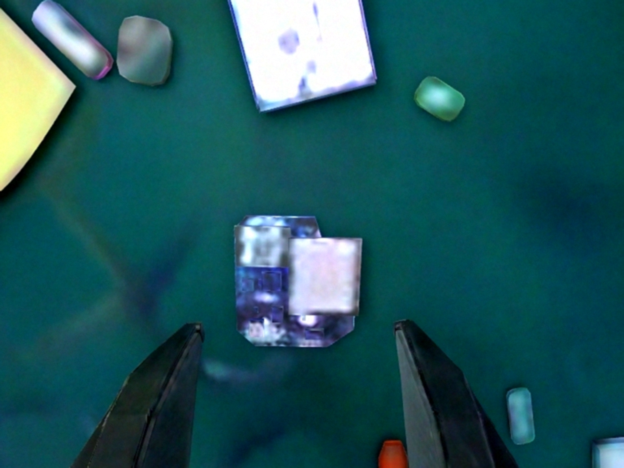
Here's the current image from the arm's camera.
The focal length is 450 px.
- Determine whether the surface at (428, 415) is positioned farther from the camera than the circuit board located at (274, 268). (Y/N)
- N.
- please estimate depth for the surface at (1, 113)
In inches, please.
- It's roughly 3.9 in from the lens.
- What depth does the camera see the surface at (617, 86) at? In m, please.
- Approximately 0.101 m.
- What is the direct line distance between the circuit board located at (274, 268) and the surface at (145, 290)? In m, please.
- About 0.034 m.
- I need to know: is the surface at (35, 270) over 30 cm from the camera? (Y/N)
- N.
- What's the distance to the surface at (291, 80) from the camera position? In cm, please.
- About 9.6 cm from the camera.
